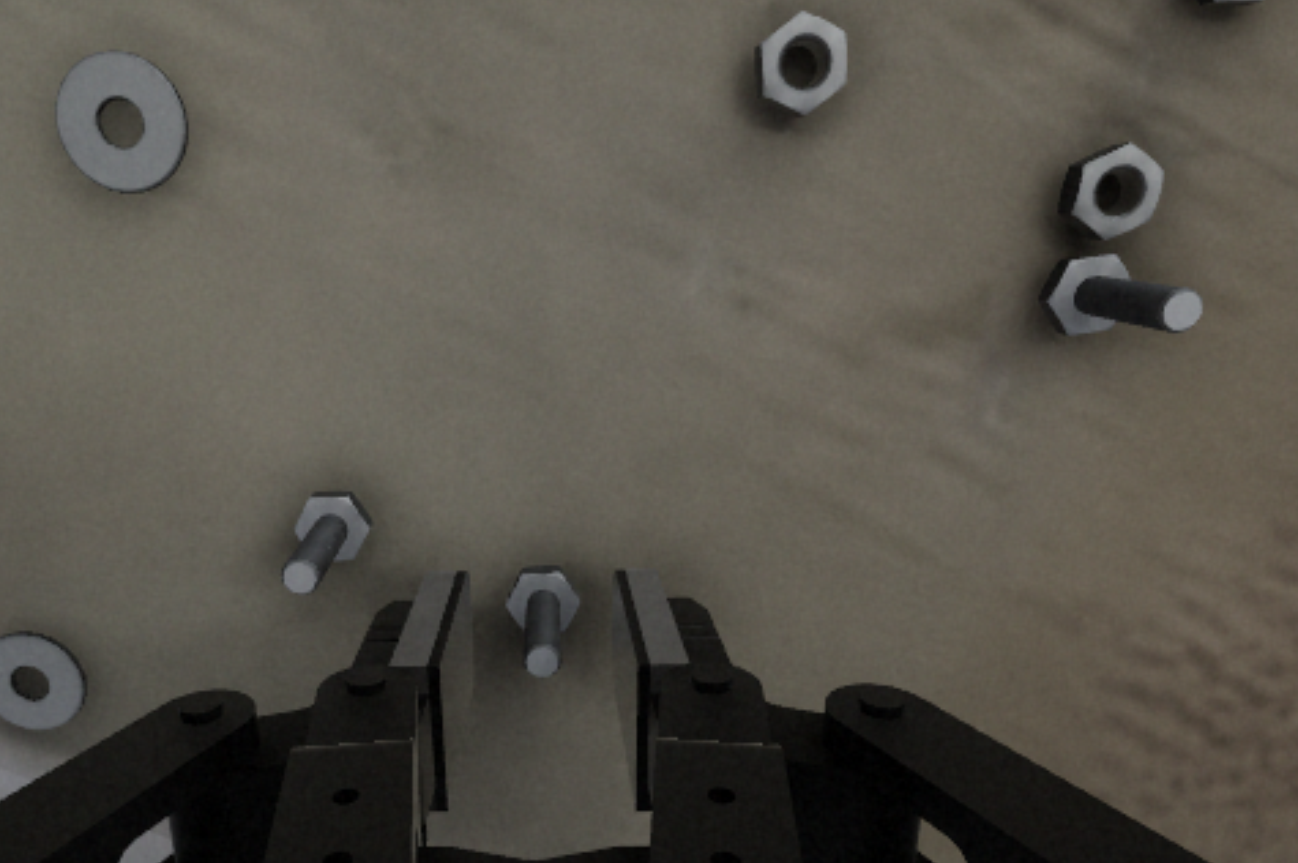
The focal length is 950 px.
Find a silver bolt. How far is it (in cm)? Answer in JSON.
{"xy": [342, 517], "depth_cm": 16.4}
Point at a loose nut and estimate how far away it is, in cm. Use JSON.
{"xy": [774, 88], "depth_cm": 13.9}
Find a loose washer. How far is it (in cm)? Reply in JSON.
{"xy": [143, 86], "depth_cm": 14.5}
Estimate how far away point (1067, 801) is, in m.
0.090
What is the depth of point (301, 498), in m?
0.168
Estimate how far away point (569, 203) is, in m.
0.151
